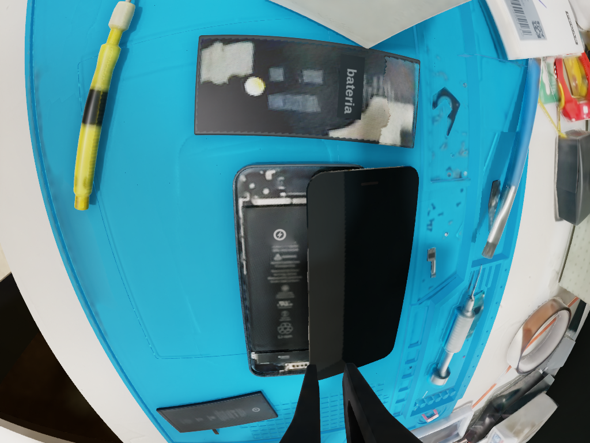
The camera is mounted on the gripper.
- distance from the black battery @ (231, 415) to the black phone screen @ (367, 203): 191 mm
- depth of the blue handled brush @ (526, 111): 121 mm
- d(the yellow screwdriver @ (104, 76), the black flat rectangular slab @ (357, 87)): 119 mm
